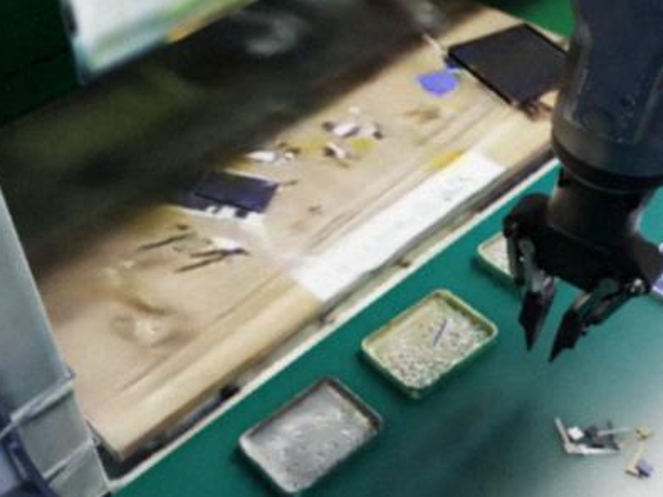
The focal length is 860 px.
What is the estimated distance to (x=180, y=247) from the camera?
0.69m

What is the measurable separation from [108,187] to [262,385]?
0.790 feet

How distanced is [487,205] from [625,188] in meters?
0.33

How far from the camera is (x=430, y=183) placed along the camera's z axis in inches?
29.21

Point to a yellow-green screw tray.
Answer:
(418, 365)

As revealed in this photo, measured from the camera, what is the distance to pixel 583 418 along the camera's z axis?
24.27 inches

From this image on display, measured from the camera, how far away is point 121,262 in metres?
0.68

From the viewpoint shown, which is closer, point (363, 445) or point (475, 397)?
point (363, 445)

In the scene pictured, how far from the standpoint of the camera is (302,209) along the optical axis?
72.1 cm

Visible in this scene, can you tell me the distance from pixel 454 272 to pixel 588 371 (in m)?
0.13

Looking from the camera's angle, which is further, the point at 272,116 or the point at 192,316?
the point at 272,116

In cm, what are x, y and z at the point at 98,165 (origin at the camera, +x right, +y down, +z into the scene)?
(-21.3, -7.6, 77.0)

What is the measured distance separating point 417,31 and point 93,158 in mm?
370

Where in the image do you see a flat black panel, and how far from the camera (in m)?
(514, 76), 0.850 m

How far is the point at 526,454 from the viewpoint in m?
0.60

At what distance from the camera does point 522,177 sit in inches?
31.84

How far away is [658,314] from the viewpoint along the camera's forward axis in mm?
686

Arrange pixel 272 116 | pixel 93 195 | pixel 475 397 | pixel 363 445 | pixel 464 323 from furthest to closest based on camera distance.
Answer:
pixel 272 116 > pixel 93 195 > pixel 464 323 > pixel 475 397 > pixel 363 445

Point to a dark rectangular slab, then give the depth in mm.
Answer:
(247,198), 726 mm

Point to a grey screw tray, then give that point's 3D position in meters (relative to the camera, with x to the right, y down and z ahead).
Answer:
[308,460], at (-0.016, 0.146, 0.587)

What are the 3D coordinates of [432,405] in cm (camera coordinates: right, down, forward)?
(7.2, 11.3, 62.5)
